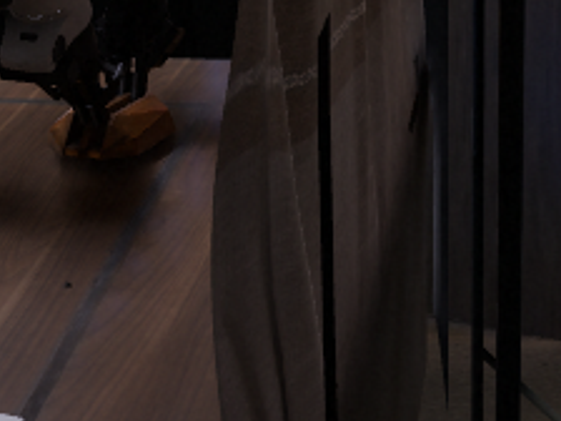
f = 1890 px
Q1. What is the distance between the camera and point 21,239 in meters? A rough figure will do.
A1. 2.1

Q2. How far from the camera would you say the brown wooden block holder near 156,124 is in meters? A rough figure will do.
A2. 2.3

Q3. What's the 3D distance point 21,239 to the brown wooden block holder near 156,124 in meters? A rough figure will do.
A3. 0.3

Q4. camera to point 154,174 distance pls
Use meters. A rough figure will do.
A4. 2.2

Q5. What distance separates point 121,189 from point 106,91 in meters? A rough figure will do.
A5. 0.1

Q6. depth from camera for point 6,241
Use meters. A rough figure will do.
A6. 2.0

